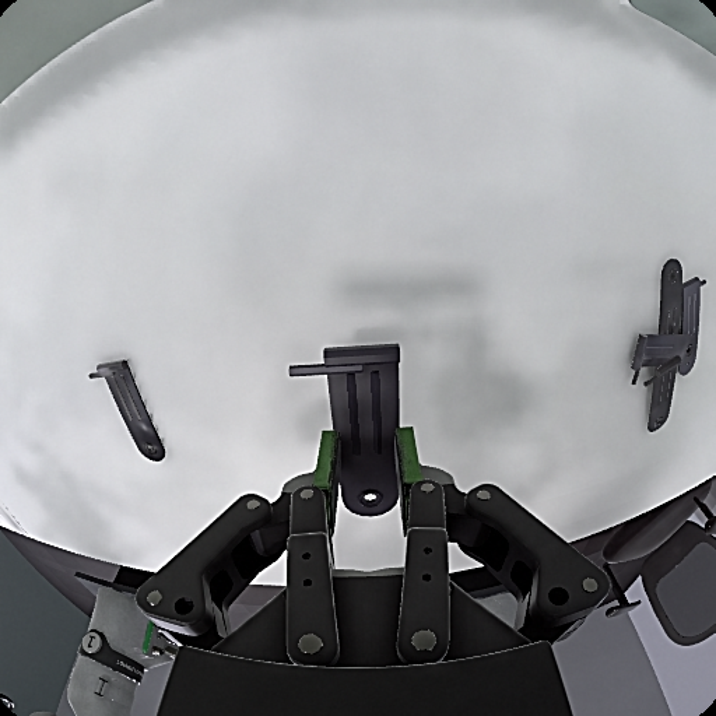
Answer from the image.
**From this vantage point, how far off is the spot at <414, 581>?
(A) 0.13 meters
(B) 0.07 meters
(C) 0.04 meters**
(B) 0.07 meters

**Length of the straight line joining the spot at <0, 330> and the spot at <511, 113>?
(A) 0.25 meters
(B) 0.47 meters
(C) 0.88 meters**
(B) 0.47 meters

**Checking: how far is the spot at <414, 581> from the spot at <504, 378>?
(A) 0.19 meters
(B) 0.11 meters
(C) 0.33 meters**
(A) 0.19 meters

**Judge whether the spot at <0, 330> lies more than 0.5 meters away from the camera.
(A) No
(B) Yes**
(A) No

**Distance of the spot at <452, 425> from the lens?
(A) 0.25 meters
(B) 0.36 meters
(C) 0.53 meters
(D) 0.78 meters**
(A) 0.25 meters

**how much behind the spot at <511, 113> is the spot at <150, 623>
(A) 0.14 meters
(B) 0.22 meters
(C) 0.33 meters**
(B) 0.22 meters

